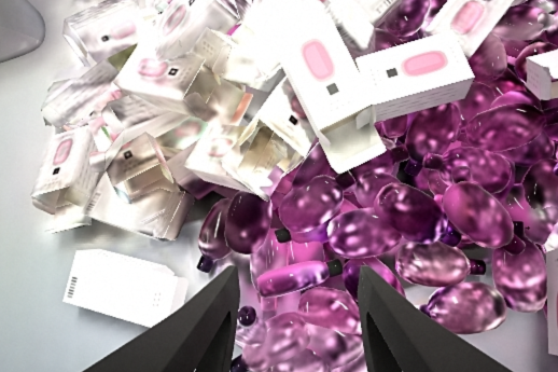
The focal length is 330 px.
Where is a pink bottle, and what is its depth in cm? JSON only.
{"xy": [451, 262], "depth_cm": 27.9}
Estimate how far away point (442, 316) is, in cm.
26.7
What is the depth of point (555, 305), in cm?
24.9
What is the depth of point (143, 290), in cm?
28.9
